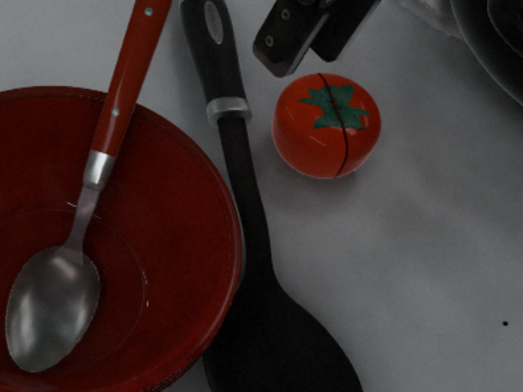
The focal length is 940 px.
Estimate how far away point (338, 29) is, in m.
0.414
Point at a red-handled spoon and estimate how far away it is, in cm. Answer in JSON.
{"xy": [41, 307], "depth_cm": 44.5}
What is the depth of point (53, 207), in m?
0.477
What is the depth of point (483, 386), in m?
0.472
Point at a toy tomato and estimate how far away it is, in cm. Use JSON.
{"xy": [367, 115], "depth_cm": 50.6}
